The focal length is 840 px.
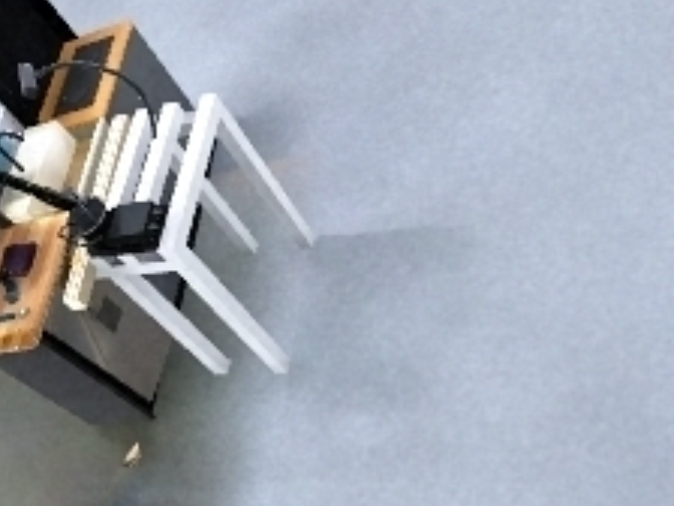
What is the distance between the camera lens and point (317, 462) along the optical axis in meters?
2.059

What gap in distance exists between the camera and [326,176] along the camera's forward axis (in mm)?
2602

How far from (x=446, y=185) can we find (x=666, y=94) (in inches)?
22.29

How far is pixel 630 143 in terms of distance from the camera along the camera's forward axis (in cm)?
225.4

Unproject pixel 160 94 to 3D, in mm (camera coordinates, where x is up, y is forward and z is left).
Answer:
(483, 2583, 543)

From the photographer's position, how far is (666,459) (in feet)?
5.837

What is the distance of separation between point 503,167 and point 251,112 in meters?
0.949

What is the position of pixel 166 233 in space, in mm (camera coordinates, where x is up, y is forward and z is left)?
(44, 1818, 373)

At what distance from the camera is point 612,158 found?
224.9 centimetres

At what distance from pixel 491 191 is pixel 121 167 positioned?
978 millimetres

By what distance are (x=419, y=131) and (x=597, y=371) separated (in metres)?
0.935

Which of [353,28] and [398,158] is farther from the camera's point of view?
[353,28]

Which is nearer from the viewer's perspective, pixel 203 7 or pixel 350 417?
pixel 350 417

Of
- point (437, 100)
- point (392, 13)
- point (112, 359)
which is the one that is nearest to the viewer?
point (112, 359)

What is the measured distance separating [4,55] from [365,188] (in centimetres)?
109.1

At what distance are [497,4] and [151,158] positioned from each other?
1.284m

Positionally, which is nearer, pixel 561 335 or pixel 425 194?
pixel 561 335

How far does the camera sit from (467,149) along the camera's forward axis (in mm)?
2447

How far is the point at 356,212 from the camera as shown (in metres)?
2.474

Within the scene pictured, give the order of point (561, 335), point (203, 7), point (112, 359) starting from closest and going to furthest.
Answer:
point (561, 335) → point (112, 359) → point (203, 7)

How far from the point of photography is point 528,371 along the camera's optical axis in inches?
78.63

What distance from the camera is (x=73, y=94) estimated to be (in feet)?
7.790

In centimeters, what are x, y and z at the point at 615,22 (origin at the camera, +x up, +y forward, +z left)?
(61.6, 250.0, -74.1)
